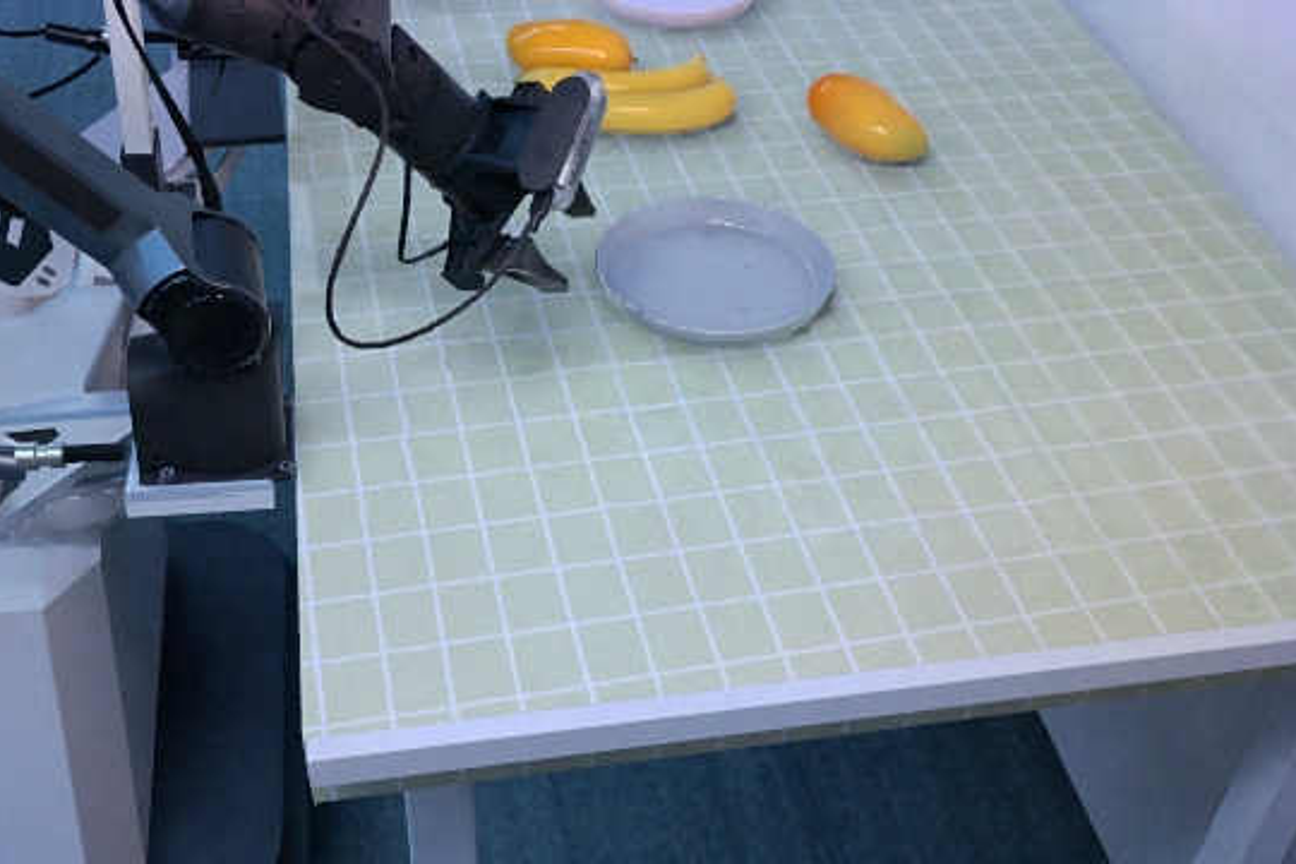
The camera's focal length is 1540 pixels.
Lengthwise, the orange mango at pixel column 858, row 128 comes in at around 0.4 ft.
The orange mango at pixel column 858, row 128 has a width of 0.2 ft.
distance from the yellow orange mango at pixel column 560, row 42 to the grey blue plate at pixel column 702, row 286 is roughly 1.1 ft
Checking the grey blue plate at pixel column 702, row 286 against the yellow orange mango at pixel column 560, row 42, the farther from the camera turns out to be the yellow orange mango.
